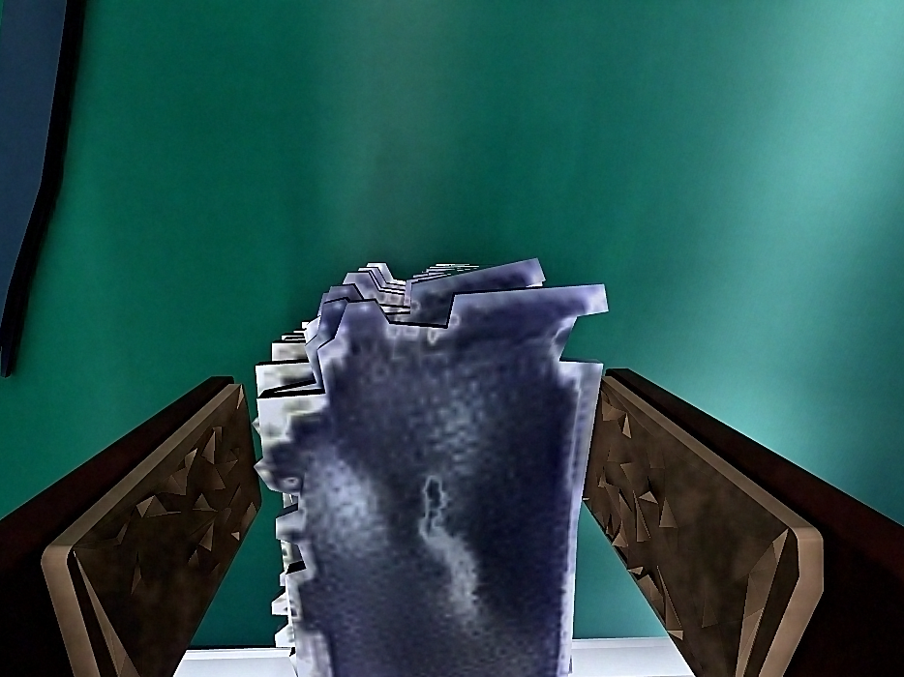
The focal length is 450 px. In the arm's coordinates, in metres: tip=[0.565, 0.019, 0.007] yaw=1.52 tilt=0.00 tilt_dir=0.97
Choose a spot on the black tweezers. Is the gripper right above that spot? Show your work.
Black tweezers: at (10, 192)
Going straight down, the gripper lands at: (419, 418)
Offset right in the picture ~ -0.082 m
Offset up in the picture ~ 0.041 m
Picture right, in the arm's axes = (cos(yaw), sin(yaw)) = (cos(1.52), sin(1.52)) = (0.051, 0.999)
Picture up, in the arm's axes = (-sin(yaw), cos(yaw)) = (-0.999, 0.051)
Move = offset right * picture right + offset up * picture up = -0.082 * (0.051, 0.999) + 0.041 * (-0.999, 0.051) = (-0.045, -0.080) m
Goal = tip + move = (0.565, 0.019) + (-0.045, -0.080) = (0.520, -0.061) m
Distance to move = sqrt((-0.045)**2 + (-0.080)**2) = 0.092 m
Lined up (within 0.02 m)? 0.092 >= 0.02, so no
